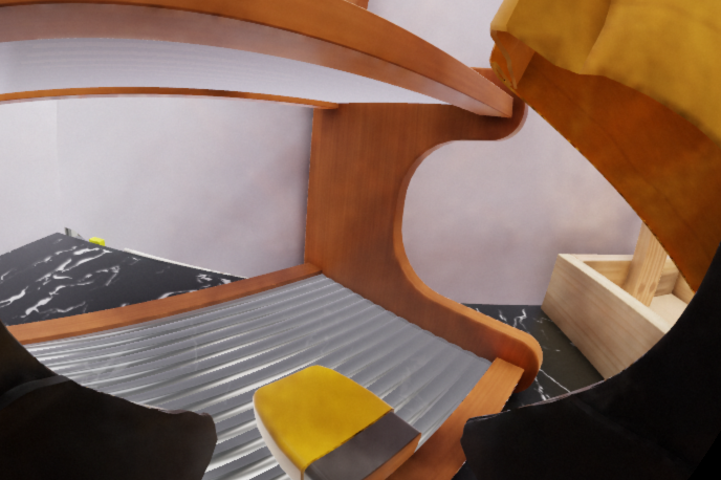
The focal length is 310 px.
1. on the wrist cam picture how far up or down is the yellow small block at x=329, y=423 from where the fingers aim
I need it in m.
Down 0.006 m
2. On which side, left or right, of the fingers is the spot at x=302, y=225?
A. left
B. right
A
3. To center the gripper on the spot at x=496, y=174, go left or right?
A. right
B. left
A
